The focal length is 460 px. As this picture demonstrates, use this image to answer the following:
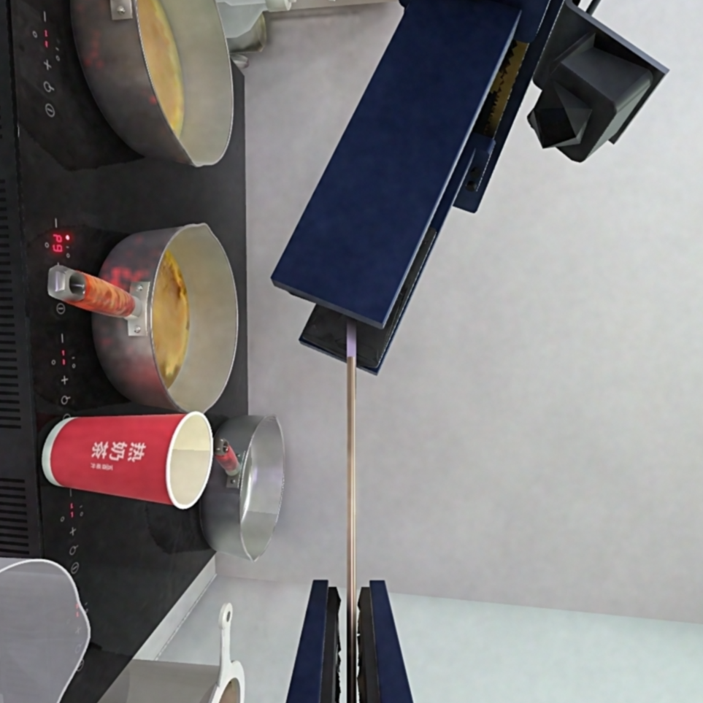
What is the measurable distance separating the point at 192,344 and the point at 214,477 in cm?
21.6

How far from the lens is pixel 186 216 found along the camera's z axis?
0.673 meters

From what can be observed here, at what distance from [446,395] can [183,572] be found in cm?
56.1

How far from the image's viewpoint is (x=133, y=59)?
0.427m

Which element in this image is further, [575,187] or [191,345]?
[575,187]

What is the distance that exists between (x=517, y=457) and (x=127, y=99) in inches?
34.05

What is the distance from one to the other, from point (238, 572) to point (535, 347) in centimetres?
81.3

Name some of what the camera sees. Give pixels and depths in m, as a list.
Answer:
- empty steel saucepan (257, 485): 0.946 m
- red paper cup (163, 469): 0.394 m
- white strainer (229, 701): 0.635 m

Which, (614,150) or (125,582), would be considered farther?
(614,150)

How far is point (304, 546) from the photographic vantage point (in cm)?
102.0

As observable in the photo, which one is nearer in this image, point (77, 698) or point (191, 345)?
point (77, 698)

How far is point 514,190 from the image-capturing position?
0.869 metres

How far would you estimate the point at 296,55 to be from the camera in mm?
891

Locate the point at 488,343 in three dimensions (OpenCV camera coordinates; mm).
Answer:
(268, -16, 911)

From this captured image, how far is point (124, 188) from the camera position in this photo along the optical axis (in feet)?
1.734

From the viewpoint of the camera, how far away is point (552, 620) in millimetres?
929

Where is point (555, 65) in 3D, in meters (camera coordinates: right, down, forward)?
(0.058, -0.081, 0.131)

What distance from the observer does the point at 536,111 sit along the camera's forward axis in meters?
0.140
